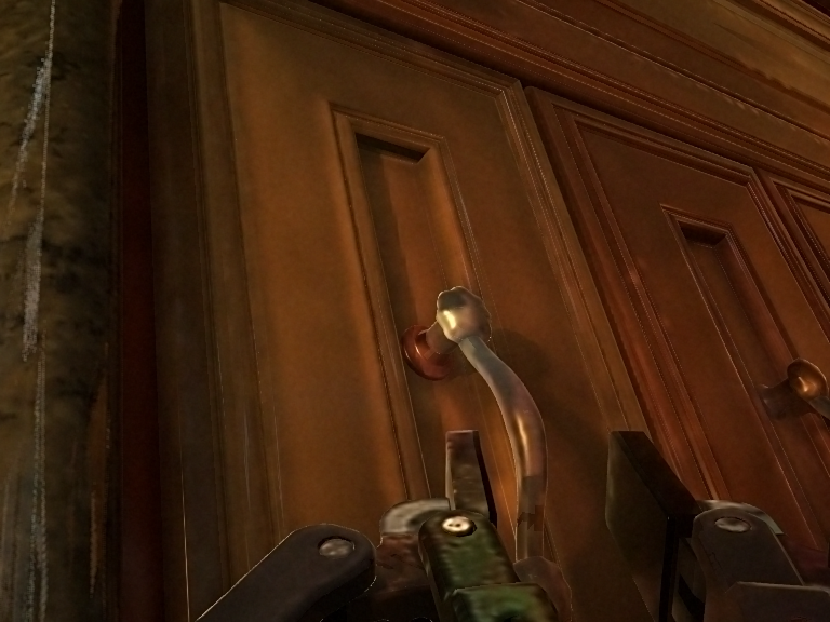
how far ahead along the gripper direction is the surface at (155,279)
Give it in inches.
2.0in
how far from the surface at (768,424) are the gripper tips right now
Give it in inches.
6.7in
After a 1.5in push forward along its pointing axis, is the end effector still shy of the surface at (163,115)? Return a boolean.
true
